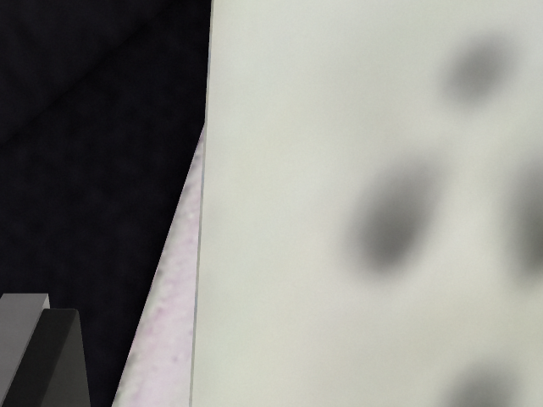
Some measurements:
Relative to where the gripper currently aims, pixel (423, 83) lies 2mm left and 15mm up.
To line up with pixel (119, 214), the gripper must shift left.
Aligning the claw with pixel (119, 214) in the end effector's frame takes 47mm left and 26mm down.
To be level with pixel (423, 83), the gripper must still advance 29mm.
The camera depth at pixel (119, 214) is 193mm.
